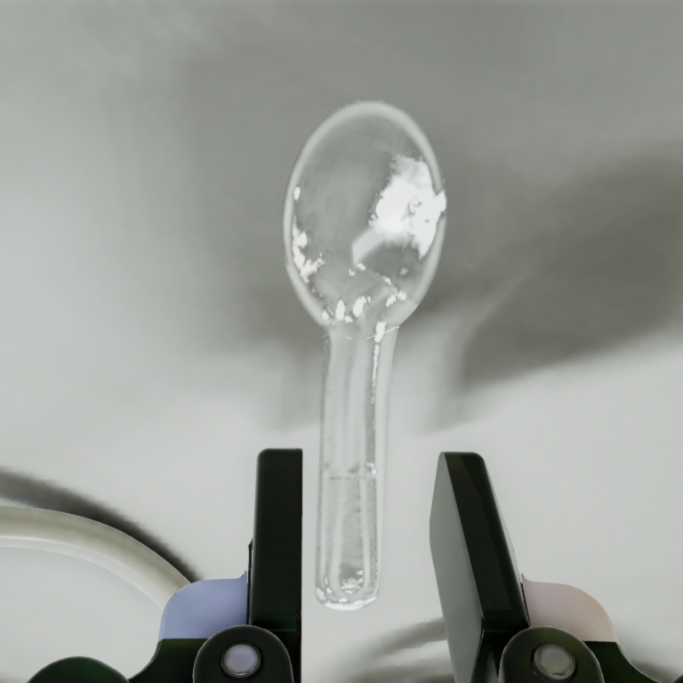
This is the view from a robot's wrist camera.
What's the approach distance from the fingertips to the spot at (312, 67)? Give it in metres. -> 0.02 m
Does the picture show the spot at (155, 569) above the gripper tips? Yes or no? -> no
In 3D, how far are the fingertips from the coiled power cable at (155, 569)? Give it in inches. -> 2 in
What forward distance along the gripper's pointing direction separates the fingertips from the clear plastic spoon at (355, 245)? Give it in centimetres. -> 2 cm
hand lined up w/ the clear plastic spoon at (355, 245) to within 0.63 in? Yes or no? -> no
